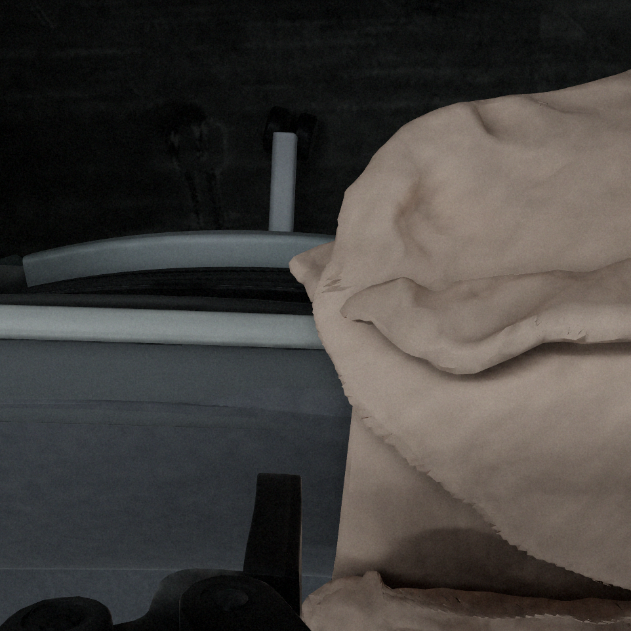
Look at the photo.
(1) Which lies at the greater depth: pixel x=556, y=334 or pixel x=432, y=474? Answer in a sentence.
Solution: When pixel x=556, y=334 and pixel x=432, y=474 are compared by camera distance, the farther is pixel x=432, y=474.
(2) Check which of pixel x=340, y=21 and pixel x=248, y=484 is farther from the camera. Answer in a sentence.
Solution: Between pixel x=248, y=484 and pixel x=340, y=21, the one that lies farther from the camera is pixel x=340, y=21.
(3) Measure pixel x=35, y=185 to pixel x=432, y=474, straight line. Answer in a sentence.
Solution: The distance separating pixel x=35, y=185 and pixel x=432, y=474 is roughly 115.7 cm.
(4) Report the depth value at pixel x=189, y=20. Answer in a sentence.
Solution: Pixel x=189, y=20 lies at roughly 121.8 cm from the camera.
